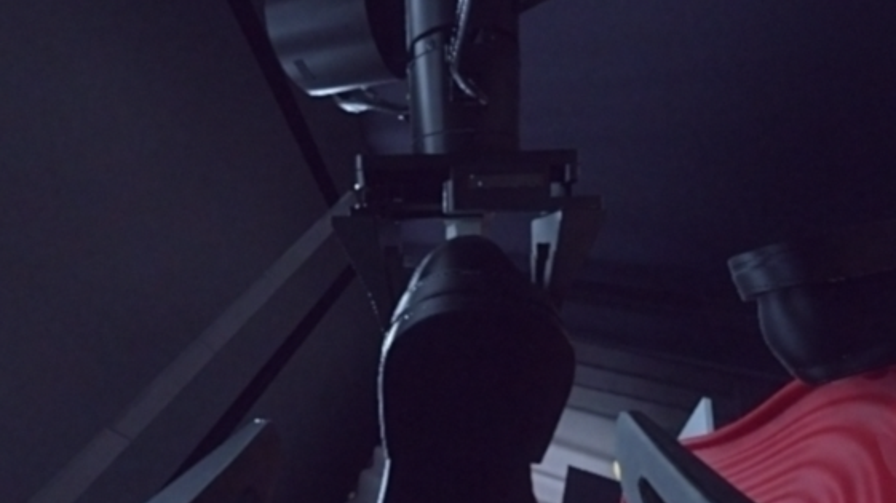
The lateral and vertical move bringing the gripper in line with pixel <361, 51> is 4.3 cm to the left and 9.2 cm up.
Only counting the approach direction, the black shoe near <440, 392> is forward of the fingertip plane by 4.0 cm.
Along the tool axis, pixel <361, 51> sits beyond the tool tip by 15.5 cm.
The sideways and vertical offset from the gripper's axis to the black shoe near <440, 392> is 0.3 cm to the left and 3.0 cm down.
